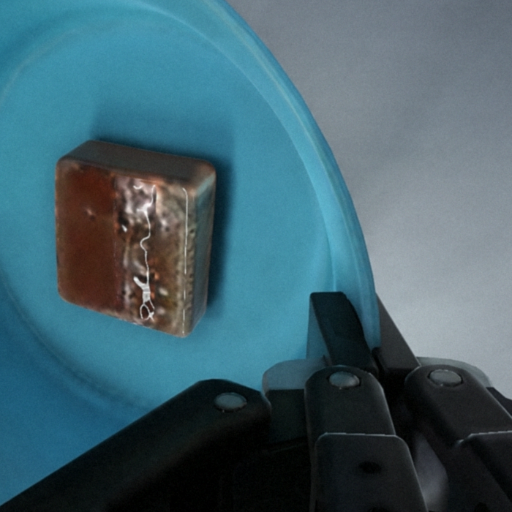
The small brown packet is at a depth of 22 centimetres.
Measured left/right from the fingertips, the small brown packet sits 5 centimetres left.
